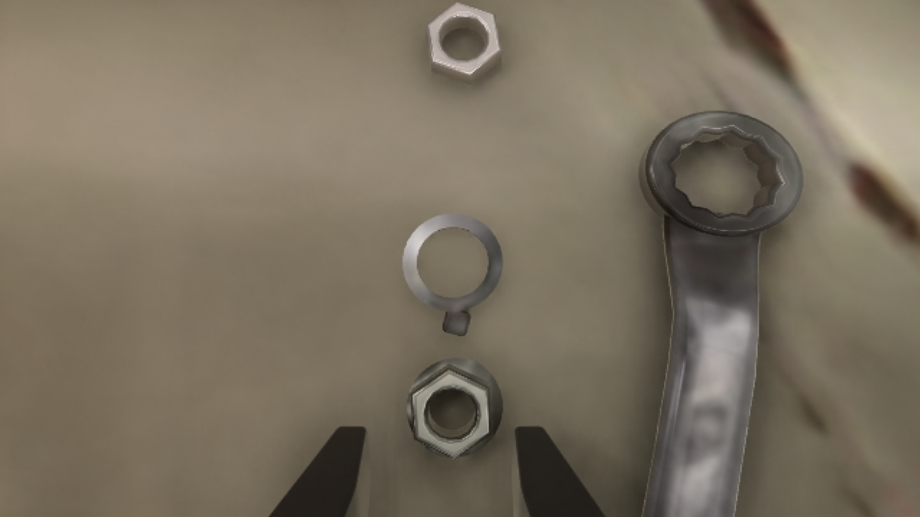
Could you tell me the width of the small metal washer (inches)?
Around 0.6 in across.
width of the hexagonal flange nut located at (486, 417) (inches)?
Around 0.6 in across.
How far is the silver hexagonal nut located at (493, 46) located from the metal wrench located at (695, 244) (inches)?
About 1.8 in, straight-line.
